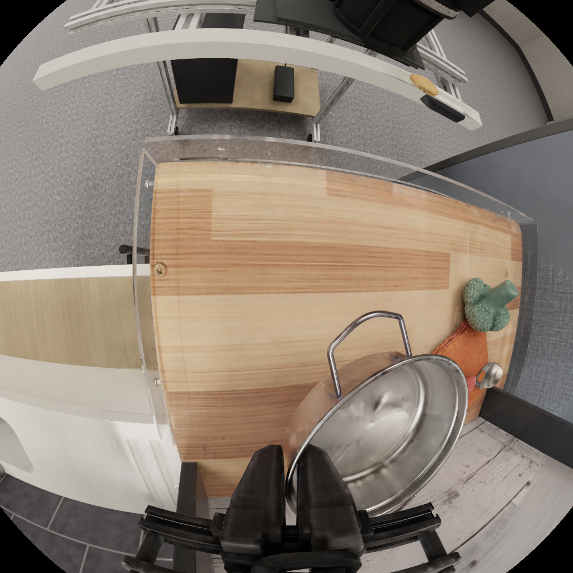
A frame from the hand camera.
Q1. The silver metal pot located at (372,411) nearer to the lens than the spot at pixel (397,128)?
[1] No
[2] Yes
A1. [2] Yes

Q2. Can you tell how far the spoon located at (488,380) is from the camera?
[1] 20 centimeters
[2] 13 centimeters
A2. [1] 20 centimeters

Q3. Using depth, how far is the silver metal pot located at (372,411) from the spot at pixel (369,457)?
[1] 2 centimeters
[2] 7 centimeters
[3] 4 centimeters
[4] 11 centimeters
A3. [3] 4 centimeters

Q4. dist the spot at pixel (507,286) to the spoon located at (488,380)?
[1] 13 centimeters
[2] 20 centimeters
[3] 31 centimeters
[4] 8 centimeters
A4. [1] 13 centimeters

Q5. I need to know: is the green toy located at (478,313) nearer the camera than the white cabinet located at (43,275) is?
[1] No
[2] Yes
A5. [2] Yes

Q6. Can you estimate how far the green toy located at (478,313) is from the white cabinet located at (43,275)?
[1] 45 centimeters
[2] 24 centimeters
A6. [1] 45 centimeters

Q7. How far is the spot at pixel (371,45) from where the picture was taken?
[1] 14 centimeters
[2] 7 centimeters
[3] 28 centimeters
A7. [1] 14 centimeters

